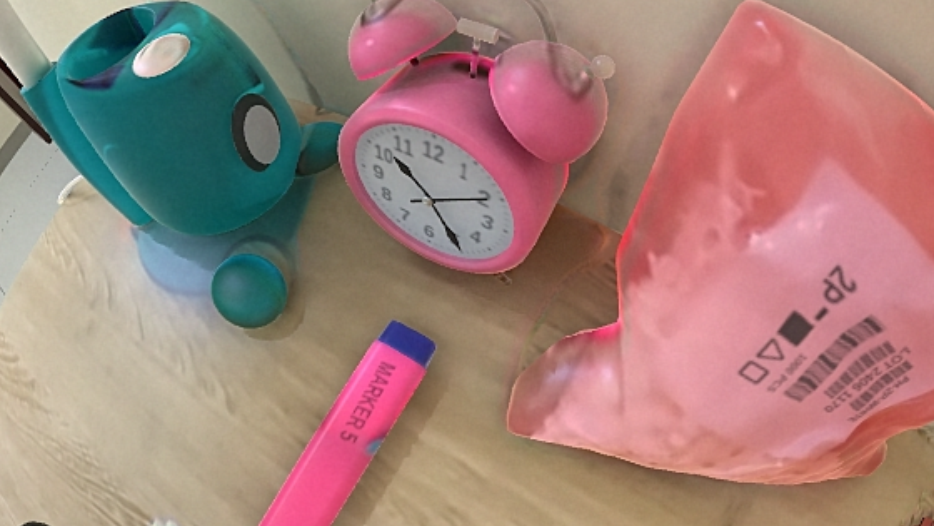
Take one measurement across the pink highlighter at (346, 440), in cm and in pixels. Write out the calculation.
Real size ≈ 2.5 cm
Edges: (320, 424), (372, 457)
Size in pixels = √((372 − 320)² + (457 − 424)²) = 62 px
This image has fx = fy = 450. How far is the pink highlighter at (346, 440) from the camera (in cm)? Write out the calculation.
Distance from the camera = focal length × real size ÷ size in pixels = 450 × 2.5 ÷ 62 = 18.1 cm
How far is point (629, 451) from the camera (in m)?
0.151
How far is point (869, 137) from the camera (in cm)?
6.3
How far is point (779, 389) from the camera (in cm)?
11.1
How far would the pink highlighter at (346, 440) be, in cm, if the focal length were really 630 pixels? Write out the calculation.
Distance from the camera = focal length × real size ÷ size in pixels = 630 × 2.5 ÷ 62 = 25.4 cm
